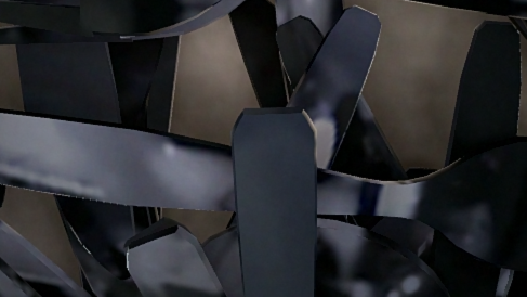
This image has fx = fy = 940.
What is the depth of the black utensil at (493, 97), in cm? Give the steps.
True span ≈ 1.2 cm
Edge pixels: (457, 91), (519, 102)
Span in the image = √((519 - 457)² + (102 - 91)²) = 63 px
Depth = focal length × true span / span in the image = 940 × 1.2 / 63 = 17.9 cm
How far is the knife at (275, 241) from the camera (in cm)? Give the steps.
True span ≈ 1.3 cm
Edge pixels: (238, 241), (316, 241)
Span in the image = 316 - 238 = 78 px
Depth = focal length × true span / span in the image = 940 × 1.3 / 78 = 15.7 cm
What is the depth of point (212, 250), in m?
0.169
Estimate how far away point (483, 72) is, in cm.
17.1
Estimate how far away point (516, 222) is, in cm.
17.5
